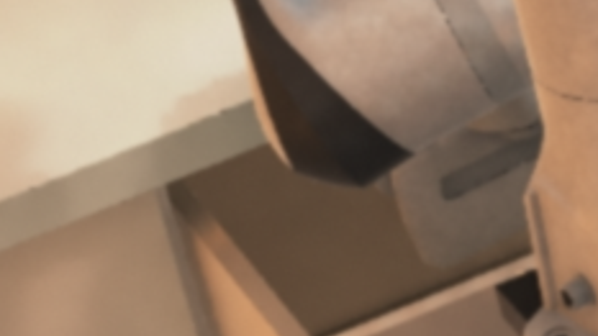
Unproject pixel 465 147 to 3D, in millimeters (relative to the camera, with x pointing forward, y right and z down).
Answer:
(2588, 92, -11)

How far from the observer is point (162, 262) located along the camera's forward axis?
2666mm

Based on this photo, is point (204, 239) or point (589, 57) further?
point (204, 239)

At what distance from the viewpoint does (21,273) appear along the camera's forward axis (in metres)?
2.64

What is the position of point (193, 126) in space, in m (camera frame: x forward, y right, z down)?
(2.621, -0.058, -0.023)

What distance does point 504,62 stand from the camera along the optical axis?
7.979ft

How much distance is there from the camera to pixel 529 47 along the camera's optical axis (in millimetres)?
2247

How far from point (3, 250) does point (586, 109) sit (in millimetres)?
501

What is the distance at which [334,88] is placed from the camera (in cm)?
243.0

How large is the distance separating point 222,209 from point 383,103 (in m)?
0.47

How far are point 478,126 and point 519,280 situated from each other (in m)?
0.22

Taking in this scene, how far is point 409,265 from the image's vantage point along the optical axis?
2.95m

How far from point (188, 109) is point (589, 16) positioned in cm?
47.8

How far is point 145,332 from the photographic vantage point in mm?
2680

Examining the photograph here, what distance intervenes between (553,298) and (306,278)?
0.62 meters

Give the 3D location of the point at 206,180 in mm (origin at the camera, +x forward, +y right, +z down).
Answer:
(2873, -56, 8)

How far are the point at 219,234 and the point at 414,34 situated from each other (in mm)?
268

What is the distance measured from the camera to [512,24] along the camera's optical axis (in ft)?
7.95

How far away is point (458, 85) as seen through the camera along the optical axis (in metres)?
2.43
